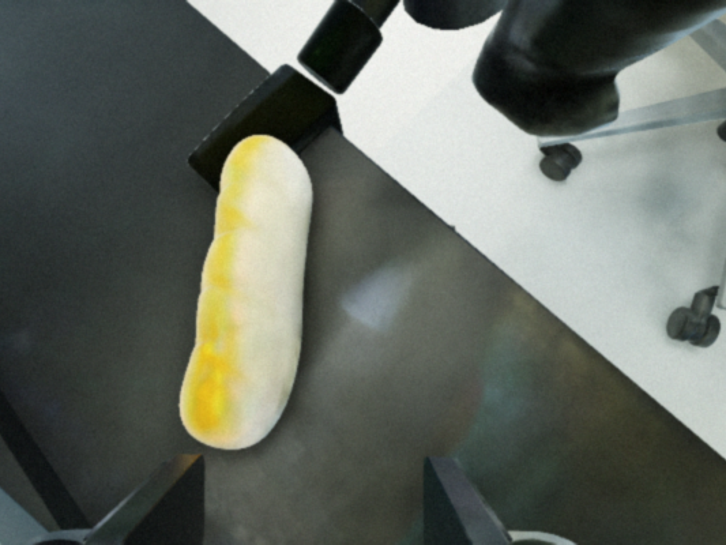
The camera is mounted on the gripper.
* **point-to-point distance the bread roll toy located at (243, 397)–the surface at (172, 217) (inches):** 3.0
* **the surface at (591, 199) or the surface at (319, 395) in front:** surface at (319, 395)
* **viewer distance to the bread roll toy located at (243, 397) (inches):** 4.7
* **est. distance the surface at (421, 515) to the surface at (591, 199) (inches):** 35.7
* **the surface at (634, 391) observed depth (inches):** 5.1
* **closest between the surface at (421, 515) and the surface at (181, 250):** surface at (421, 515)
* **the surface at (172, 217) distance from viewpoint (inches):** 6.2
